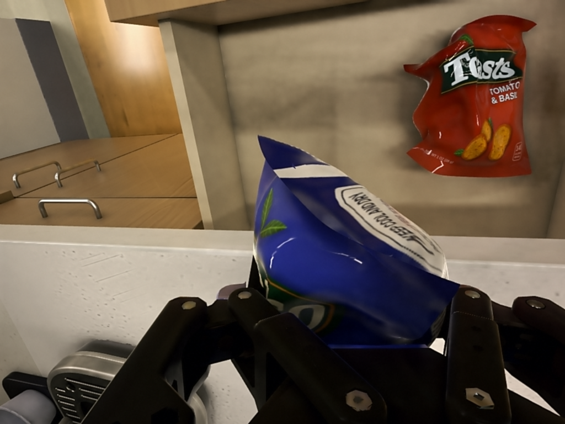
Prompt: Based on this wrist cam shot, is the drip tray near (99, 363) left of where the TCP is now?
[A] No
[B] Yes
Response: [B] Yes

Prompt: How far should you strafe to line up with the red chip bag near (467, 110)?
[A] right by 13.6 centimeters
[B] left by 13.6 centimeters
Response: [A] right by 13.6 centimeters

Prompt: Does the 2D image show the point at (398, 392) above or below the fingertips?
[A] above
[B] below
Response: [B] below

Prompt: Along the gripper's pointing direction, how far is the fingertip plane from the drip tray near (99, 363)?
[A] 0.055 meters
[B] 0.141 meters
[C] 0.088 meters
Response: [B] 0.141 meters

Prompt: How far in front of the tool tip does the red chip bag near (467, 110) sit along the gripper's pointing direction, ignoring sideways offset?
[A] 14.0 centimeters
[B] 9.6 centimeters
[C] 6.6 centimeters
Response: [A] 14.0 centimeters

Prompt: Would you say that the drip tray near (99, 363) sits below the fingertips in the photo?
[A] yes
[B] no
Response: [A] yes

